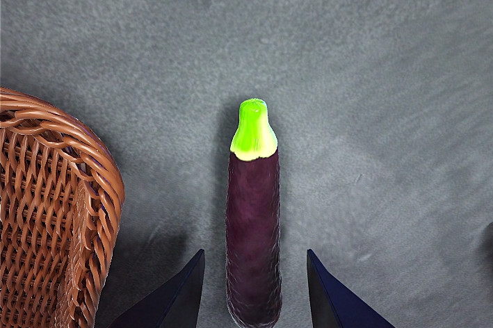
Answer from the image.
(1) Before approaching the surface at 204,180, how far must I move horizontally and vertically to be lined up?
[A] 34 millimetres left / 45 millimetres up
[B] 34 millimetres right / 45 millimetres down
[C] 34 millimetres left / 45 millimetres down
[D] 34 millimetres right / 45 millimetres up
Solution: A
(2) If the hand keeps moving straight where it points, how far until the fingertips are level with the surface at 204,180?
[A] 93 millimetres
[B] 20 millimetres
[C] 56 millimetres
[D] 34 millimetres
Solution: B
